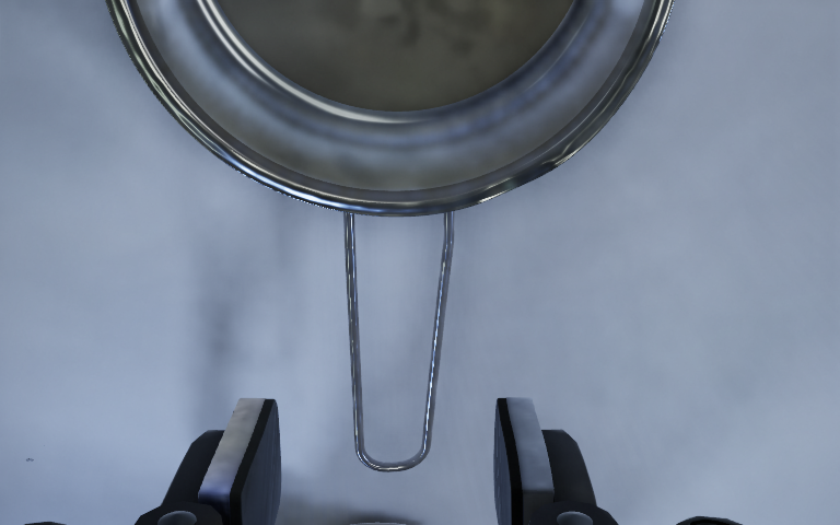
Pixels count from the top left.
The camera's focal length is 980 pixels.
Across and up/down, how far is the pan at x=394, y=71 from where the TCP is pointing? Answer in a sentence.
=> The offset is 0.1 cm to the right and 6.4 cm up.
am I lined up on pixel x=611, y=165 to within 4.4 cm
Write 1 for yes and 0 for no.
=> 0
how to center the jaws on pixel x=458, y=166? left or right, up or down, how much
Answer in a sentence.
=> The offset is 1.4 cm to the right and 4.6 cm up.
What distance is pixel x=440, y=39 from the robot's fingertips? Tell me briefly.
=> 8.0 cm in a straight line.
